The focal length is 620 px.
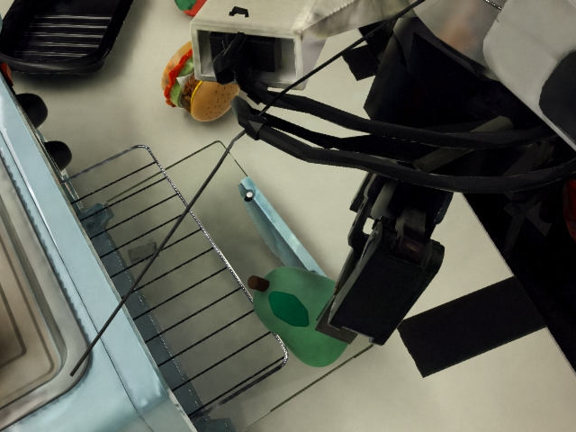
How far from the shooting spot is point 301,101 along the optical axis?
0.625ft

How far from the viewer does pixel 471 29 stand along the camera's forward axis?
0.663 ft

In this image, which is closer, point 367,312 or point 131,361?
point 367,312

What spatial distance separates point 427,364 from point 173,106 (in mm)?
366

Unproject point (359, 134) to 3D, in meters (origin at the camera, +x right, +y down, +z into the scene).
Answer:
(0.073, -0.083, 0.636)

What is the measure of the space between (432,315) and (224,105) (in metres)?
0.292

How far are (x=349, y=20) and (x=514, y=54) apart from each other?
0.173 feet

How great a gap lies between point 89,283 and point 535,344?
1.158 feet

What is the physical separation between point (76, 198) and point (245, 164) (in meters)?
0.166

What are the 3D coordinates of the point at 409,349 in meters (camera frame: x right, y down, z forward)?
(0.097, 0.107, 0.501)

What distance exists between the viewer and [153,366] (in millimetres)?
293

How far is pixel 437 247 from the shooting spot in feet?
0.800

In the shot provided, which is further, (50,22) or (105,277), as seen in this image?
(50,22)

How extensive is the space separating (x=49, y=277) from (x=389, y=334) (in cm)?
17.6

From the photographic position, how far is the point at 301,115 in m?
0.657

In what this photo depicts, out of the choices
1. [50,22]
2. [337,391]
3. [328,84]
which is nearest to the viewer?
[337,391]

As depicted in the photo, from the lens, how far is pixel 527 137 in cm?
20.4

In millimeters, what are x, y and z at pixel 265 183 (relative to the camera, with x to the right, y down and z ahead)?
(-22, -32, 609)

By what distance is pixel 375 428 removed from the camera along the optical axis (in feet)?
1.534

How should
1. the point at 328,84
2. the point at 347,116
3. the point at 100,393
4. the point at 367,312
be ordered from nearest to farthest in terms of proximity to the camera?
the point at 347,116
the point at 367,312
the point at 100,393
the point at 328,84

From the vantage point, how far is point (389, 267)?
24.4cm

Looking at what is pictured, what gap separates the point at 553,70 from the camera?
0.621 ft

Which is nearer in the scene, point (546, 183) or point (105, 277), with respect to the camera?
point (546, 183)
